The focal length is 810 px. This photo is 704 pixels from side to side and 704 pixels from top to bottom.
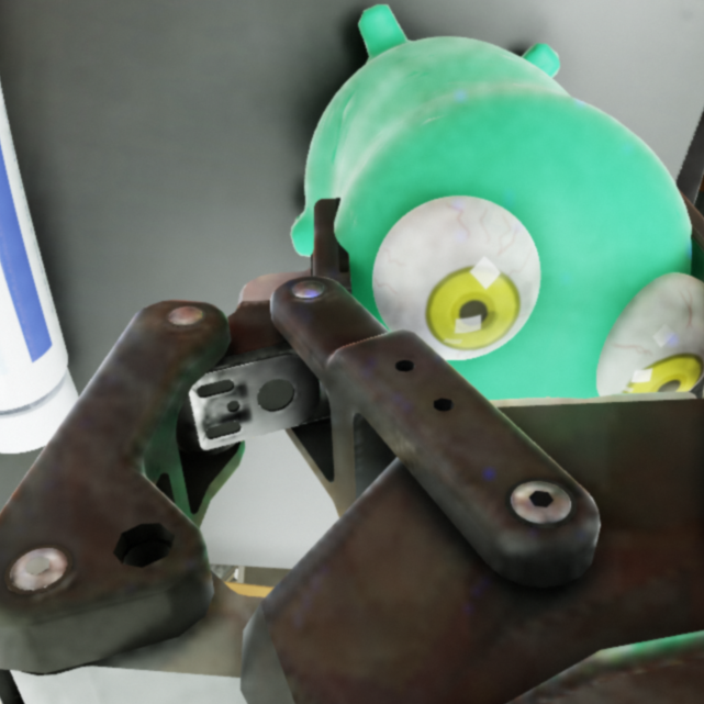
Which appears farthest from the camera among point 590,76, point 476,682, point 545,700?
point 590,76

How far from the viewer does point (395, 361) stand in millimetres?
99

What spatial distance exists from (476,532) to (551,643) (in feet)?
0.04

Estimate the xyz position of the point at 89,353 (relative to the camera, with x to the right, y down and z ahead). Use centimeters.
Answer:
(-8.3, 0.0, 25.7)

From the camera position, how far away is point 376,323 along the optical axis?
0.375 ft

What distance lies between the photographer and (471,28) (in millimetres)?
212

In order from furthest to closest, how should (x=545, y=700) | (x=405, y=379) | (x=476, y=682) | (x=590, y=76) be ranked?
(x=590, y=76) > (x=405, y=379) > (x=476, y=682) > (x=545, y=700)

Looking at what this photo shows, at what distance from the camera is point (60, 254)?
239mm

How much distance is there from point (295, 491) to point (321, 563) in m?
0.21

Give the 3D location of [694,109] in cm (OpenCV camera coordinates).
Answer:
(9.7, -6.9, 22.6)

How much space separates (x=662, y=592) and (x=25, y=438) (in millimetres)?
200

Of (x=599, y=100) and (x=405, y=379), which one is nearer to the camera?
(x=405, y=379)

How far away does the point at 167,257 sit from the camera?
0.792 feet

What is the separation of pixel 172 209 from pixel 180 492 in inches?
5.55

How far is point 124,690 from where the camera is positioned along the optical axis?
3.20 inches

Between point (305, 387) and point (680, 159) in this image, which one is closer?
point (305, 387)

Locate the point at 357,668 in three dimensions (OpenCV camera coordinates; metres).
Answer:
(0.000, 0.028, 0.071)

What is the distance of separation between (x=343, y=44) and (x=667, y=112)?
0.306 ft

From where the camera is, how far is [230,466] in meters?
0.13

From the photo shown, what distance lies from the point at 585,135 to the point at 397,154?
3.1 centimetres

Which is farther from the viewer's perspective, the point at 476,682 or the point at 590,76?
the point at 590,76

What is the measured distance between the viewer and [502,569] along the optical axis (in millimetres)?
77

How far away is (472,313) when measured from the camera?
120mm
